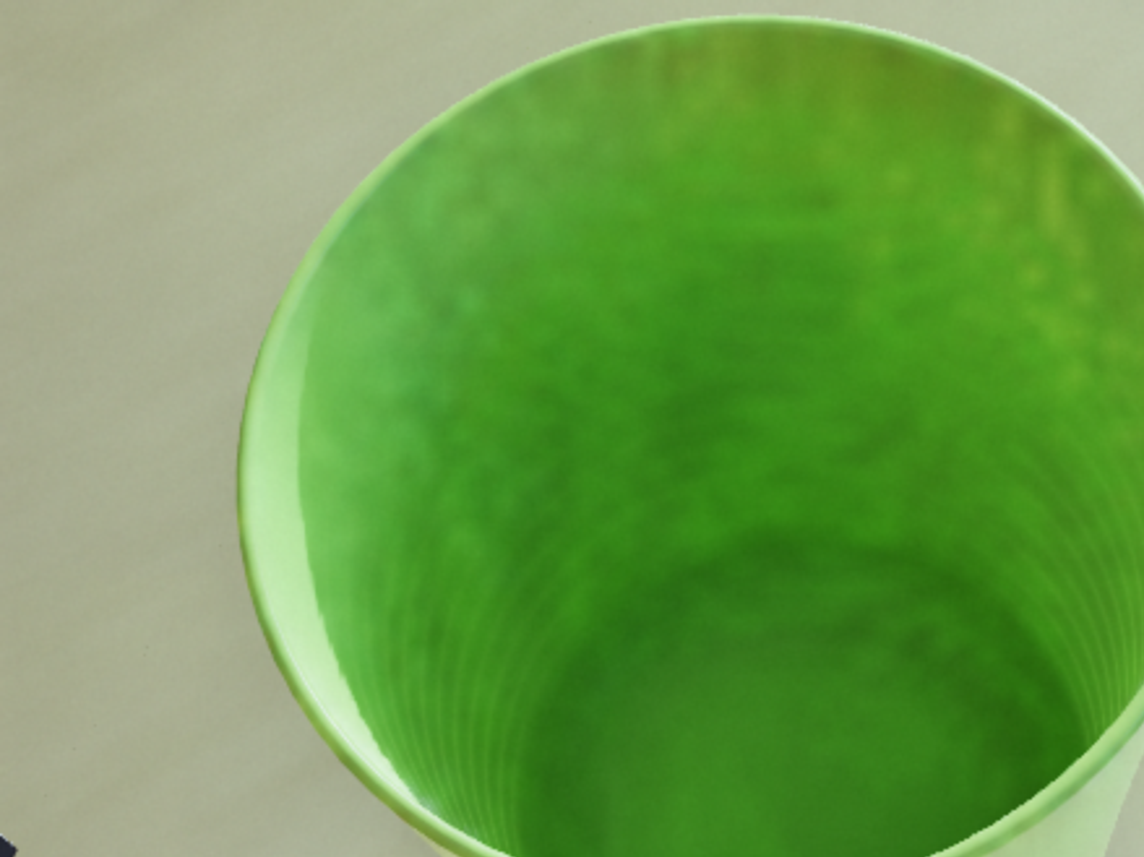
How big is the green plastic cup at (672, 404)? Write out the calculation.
Actual span: about 7.9 cm
Edge pixels: (405, 141), (1109, 836)
Span in pixels = sqrt((1109 - 405)^2 + (836 - 141)^2) = 989 px
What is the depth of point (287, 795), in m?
0.378
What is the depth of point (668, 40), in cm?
30.9
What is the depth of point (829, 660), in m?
0.377
